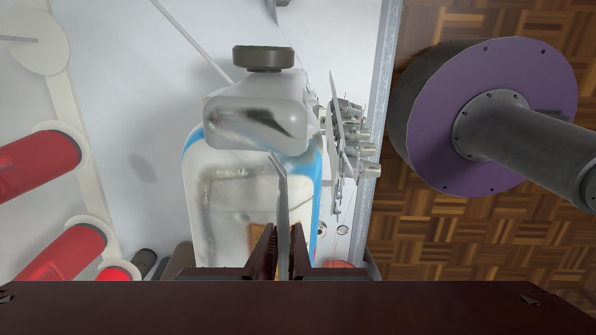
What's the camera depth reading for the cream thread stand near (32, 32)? 308 mm
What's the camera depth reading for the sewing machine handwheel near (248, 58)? 313 mm
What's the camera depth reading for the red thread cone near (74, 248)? 368 mm
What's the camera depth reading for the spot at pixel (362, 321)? 66 mm
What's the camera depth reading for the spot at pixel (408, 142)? 976 mm
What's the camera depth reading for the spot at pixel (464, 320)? 67 mm
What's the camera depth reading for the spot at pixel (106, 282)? 83 mm
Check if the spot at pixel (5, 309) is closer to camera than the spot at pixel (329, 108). yes
